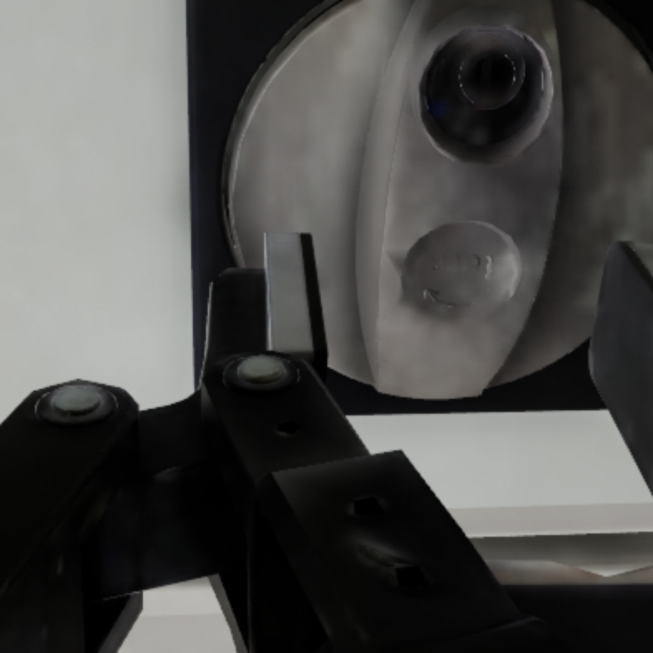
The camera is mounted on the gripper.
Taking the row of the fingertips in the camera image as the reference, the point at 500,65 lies above it.
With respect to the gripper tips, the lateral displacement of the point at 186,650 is 44 mm left.
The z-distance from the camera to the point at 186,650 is 241 mm.
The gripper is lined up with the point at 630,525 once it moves 45 mm right and 71 mm down.
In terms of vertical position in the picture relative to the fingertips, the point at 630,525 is further down.
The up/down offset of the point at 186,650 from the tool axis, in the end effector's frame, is 94 mm down.
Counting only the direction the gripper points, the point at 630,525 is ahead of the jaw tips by 36 mm.
